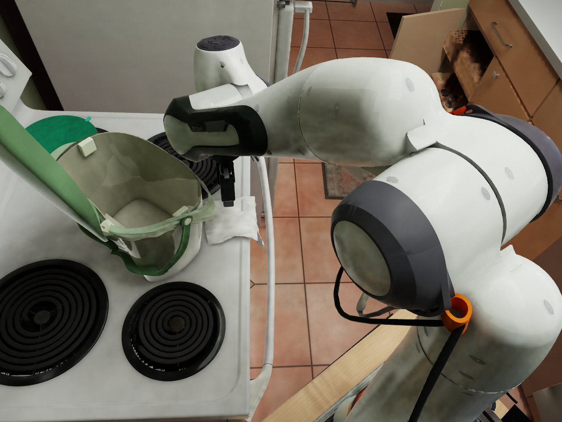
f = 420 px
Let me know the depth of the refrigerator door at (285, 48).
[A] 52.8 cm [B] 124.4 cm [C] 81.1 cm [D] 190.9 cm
[B]
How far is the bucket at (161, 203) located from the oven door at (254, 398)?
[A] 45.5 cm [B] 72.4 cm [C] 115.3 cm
[A]
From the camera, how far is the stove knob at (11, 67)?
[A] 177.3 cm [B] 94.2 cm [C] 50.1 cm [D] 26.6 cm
[B]
